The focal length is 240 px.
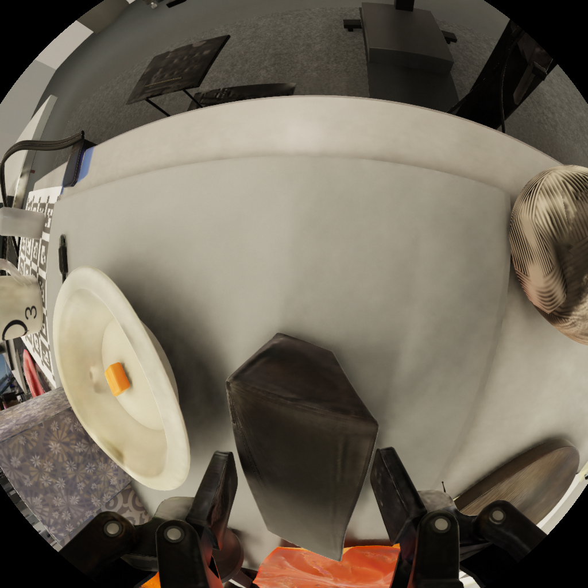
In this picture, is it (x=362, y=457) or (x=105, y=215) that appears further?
(x=105, y=215)

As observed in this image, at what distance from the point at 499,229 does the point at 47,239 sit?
0.422 m

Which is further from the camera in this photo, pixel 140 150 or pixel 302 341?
pixel 140 150

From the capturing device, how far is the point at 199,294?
12.5cm

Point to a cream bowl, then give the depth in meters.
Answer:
(80, 317), 0.130 meters

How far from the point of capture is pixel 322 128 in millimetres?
110

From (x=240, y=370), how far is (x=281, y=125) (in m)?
0.128

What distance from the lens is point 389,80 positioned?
63.5 centimetres

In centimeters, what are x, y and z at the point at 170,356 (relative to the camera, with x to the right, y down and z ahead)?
(-7.7, 3.9, 13.4)

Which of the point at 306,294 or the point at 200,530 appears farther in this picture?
the point at 306,294

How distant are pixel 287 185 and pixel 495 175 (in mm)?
118

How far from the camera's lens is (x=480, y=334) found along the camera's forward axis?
94 millimetres

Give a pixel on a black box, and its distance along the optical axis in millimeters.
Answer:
(312, 461), 60 millimeters

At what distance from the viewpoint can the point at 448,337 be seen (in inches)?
3.87

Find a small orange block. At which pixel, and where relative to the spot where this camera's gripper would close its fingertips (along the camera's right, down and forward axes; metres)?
(116, 387), offset (-0.132, -0.003, 0.048)

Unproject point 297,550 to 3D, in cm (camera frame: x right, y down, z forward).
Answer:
(0.3, 17.6, 9.8)

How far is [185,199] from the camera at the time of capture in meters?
0.122

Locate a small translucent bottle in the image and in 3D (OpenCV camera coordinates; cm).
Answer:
[34, 225], at (-33.6, -8.9, 17.1)

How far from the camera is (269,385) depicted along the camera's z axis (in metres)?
0.070

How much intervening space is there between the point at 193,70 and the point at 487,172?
40.9 centimetres

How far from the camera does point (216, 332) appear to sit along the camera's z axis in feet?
0.407
